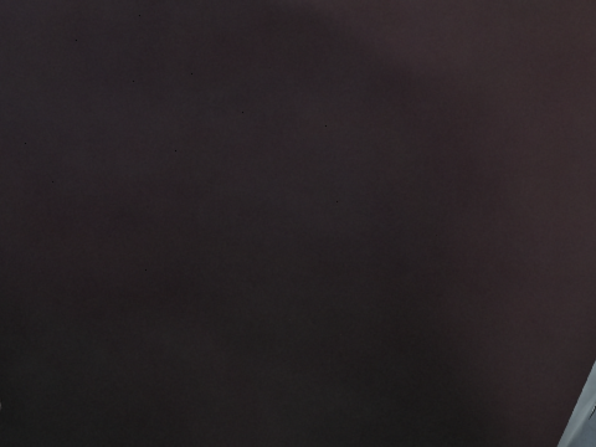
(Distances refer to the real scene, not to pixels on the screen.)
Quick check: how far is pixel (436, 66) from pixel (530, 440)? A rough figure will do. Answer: 3 in
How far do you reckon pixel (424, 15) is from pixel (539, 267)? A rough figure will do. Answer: 2 in
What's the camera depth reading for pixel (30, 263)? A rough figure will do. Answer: 6 in
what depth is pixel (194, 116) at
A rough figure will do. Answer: 5 in
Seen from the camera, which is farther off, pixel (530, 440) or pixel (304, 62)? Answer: pixel (530, 440)
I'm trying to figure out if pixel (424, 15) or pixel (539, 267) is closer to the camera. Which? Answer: pixel (424, 15)
